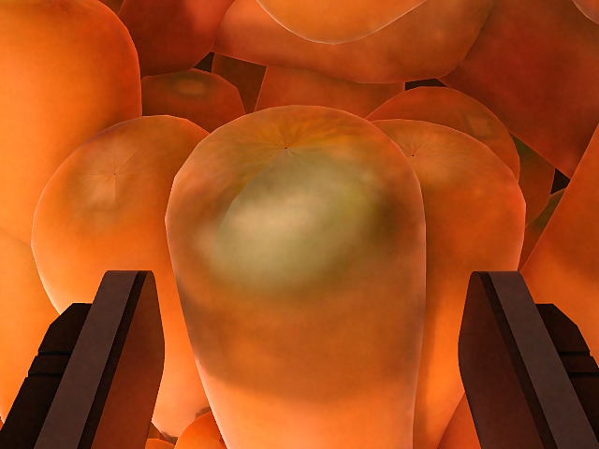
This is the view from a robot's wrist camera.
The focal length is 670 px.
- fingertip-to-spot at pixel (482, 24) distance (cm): 9
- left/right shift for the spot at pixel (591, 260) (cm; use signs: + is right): 5
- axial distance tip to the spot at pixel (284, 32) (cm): 8
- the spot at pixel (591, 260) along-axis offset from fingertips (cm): 2
